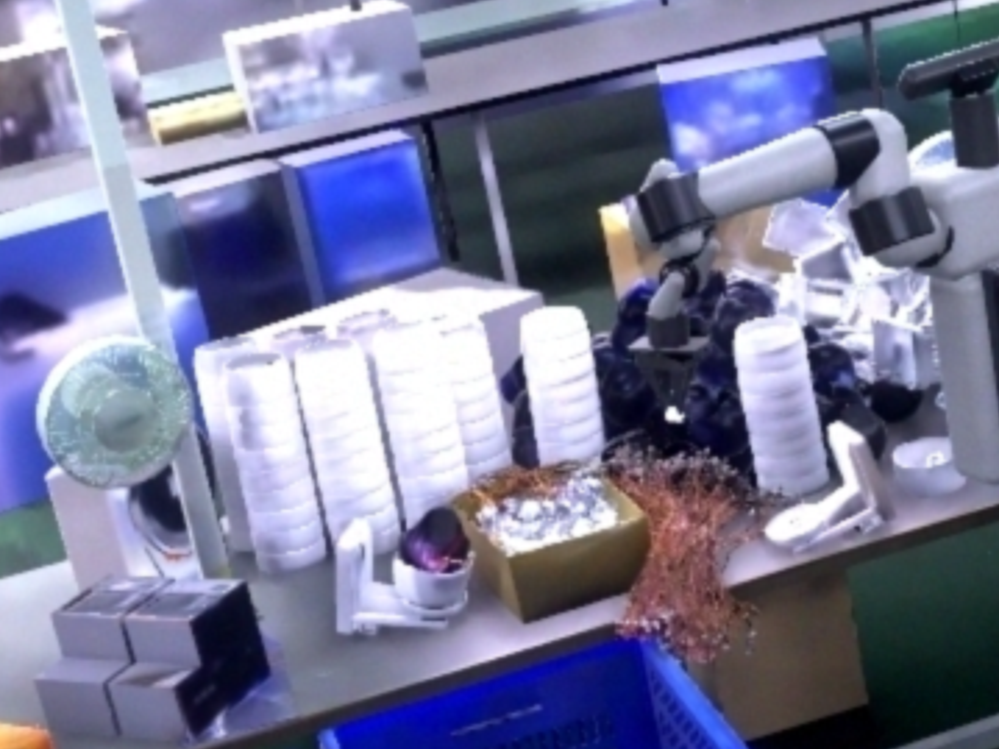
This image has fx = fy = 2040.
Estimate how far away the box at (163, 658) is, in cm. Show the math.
Actual size: about 28.3 cm
Edges: (61, 655), (269, 663)
Size in pixels = sqrt((269 - 61)^2 + (663 - 655)^2) = 208 px
Distance = focal length * actual size / size in pixels = 2040 * 28.3 / 208 = 277.6 cm
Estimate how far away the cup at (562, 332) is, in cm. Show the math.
Actual size: about 10.7 cm
Edges: (520, 332), (589, 332)
Size in pixels = 589 - 520 = 69 px
Distance = focal length * actual size / size in pixels = 2040 * 10.7 / 69 = 316.3 cm
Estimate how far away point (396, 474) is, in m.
3.248
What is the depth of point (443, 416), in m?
3.137
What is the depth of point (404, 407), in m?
3.113
